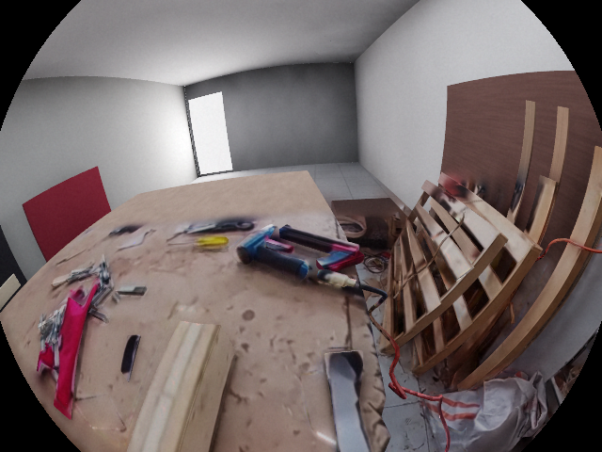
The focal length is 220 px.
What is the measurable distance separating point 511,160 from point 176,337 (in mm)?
1497

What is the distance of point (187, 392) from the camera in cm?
14.1

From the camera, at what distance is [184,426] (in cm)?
10.9

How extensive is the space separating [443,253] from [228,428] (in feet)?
3.85

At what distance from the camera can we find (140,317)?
29.1 cm

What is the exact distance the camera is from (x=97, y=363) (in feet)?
0.62

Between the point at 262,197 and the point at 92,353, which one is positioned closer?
the point at 92,353

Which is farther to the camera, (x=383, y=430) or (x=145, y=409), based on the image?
(x=383, y=430)

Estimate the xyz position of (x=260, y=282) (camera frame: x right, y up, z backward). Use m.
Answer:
(-0.073, -0.101, -0.374)

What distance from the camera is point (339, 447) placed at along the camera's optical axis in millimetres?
131

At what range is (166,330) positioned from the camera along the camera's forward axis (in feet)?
0.90

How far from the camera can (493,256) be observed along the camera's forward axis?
0.62 metres

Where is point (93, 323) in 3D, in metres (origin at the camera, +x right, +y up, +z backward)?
(-0.411, -0.193, -0.258)

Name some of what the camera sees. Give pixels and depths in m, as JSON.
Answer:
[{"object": "long thin red cord", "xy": [401, 391], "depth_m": 0.251}, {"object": "small flat scrap", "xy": [126, 364], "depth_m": 0.200}]

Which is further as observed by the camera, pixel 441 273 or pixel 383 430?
pixel 441 273

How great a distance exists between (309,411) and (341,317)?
0.15 metres

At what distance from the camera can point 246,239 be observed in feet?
1.41

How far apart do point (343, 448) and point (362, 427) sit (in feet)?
0.10
